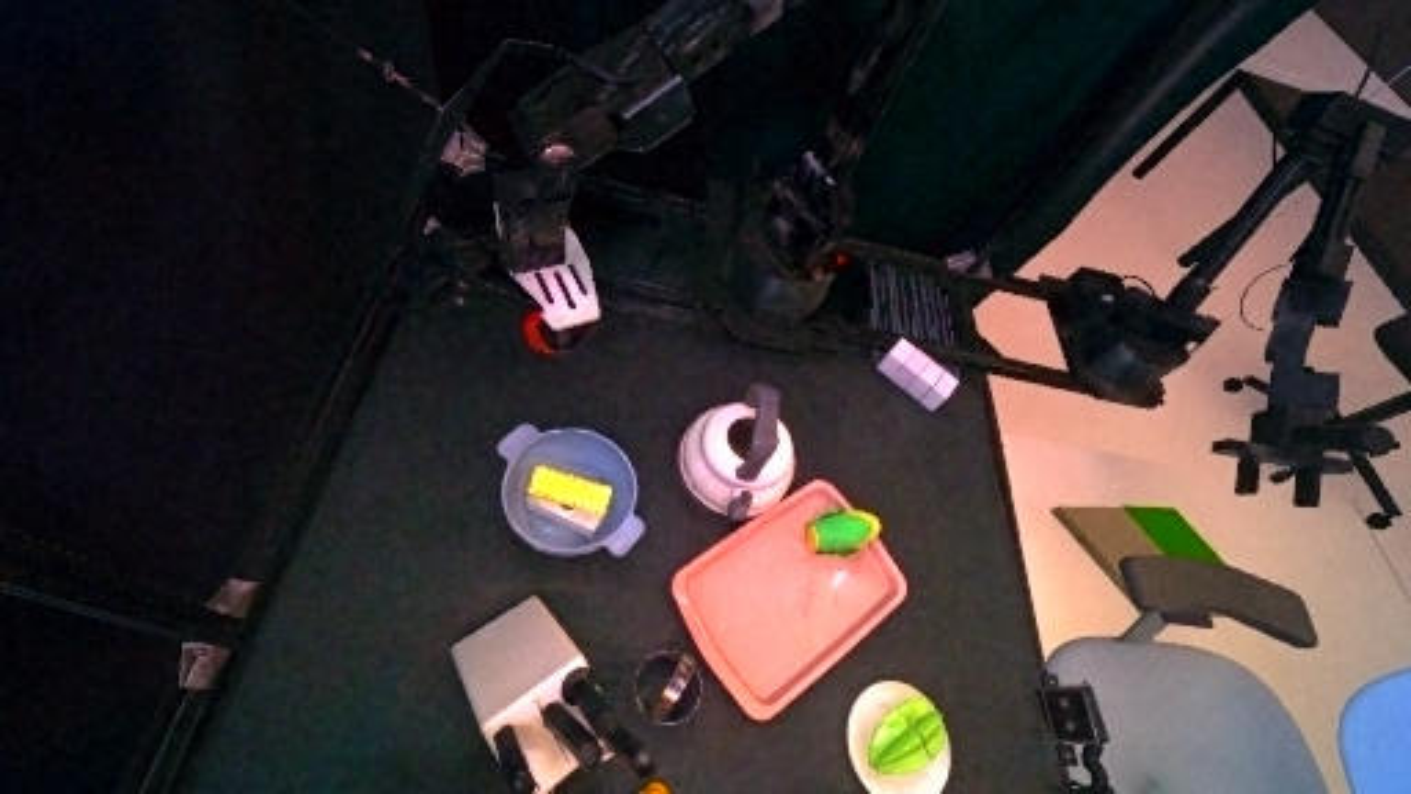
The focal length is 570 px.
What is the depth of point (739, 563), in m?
0.572
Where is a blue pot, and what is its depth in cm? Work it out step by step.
Location: (607, 456)
Edges: (501, 490), (636, 490)
Size in the image = 636 - 501 = 135 px
Real size ≈ 12.4 cm
Depth = focal length * real size / size in the image = 570 * 12.4 / 135 = 52.4 cm
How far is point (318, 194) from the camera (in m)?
0.469
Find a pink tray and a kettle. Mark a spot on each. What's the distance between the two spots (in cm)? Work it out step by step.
Pink tray: at (767, 627), depth ≈ 54.7 cm
Kettle: at (753, 461), depth ≈ 51.8 cm
Gap across the image ≈ 16.3 cm
Depth gap = 54.7 - 51.8 = 2.9 cm
Distance = sqrt(gap across the image^2 + depth gap^2) = sqrt(16.3^2 + 2.9^2) = 16.6 cm
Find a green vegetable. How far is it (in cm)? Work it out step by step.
Location: (916, 742)
Edges: (876, 771), (936, 711)
Size in the image = sqrt((936 - 876)^2 + (771 - 711)^2) = 85 px
Real size ≈ 7.4 cm
Depth = focal length * real size / size in the image = 570 * 7.4 / 85 = 49.6 cm
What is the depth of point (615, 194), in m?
0.793
